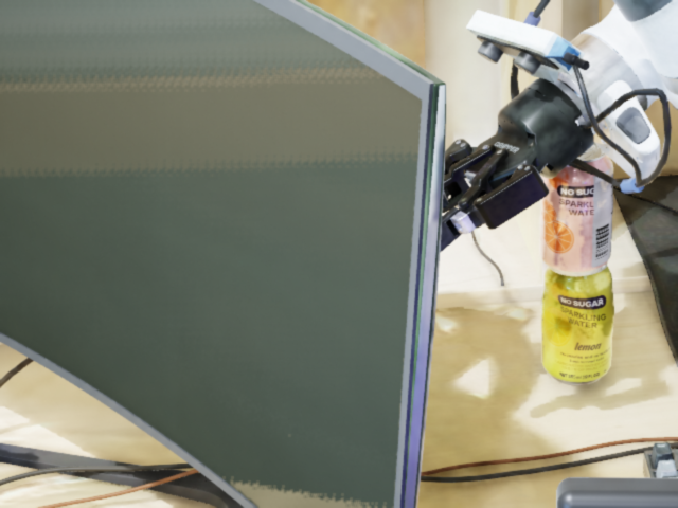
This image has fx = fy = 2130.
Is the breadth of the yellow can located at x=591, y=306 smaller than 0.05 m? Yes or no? No.
